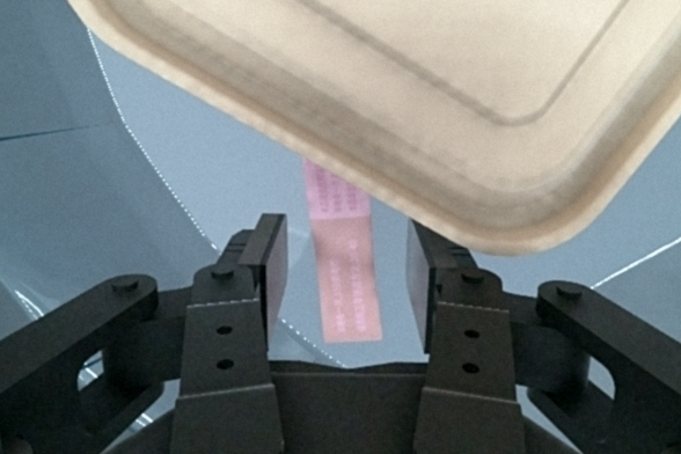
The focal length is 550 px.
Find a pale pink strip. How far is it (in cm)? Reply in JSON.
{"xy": [332, 193], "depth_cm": 15.6}
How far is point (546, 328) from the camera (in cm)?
10.8
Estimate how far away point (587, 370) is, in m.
0.111
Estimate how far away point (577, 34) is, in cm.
10.0
